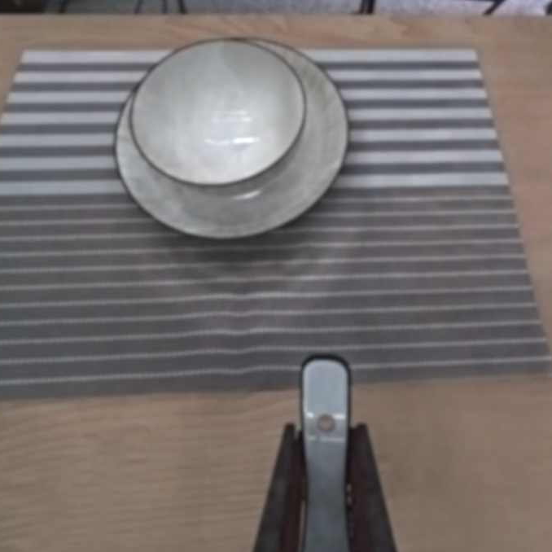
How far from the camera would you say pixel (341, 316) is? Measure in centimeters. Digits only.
25.3
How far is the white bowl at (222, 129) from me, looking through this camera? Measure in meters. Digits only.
0.266
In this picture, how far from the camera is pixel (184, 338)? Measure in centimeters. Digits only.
26.7
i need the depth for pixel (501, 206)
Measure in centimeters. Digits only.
24.5
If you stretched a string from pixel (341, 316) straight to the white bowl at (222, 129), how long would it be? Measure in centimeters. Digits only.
17.9
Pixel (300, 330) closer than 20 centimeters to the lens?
No.
